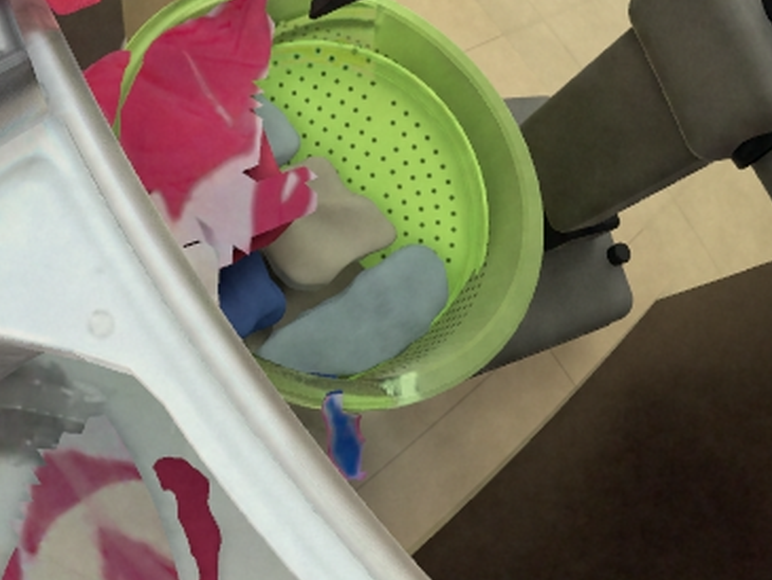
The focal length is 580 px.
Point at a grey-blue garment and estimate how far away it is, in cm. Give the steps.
Location: (356, 318)
Edges: (339, 292), (385, 361)
Size in pixels = √((385 - 339)² + (361 - 292)²) = 83 px
Real size ≈ 8.0 cm
Distance = focal length · real size / size in pixels = 580 · 8.0 / 83 = 55.9 cm
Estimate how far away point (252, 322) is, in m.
0.499
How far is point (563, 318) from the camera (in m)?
0.976
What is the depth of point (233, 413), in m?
0.178
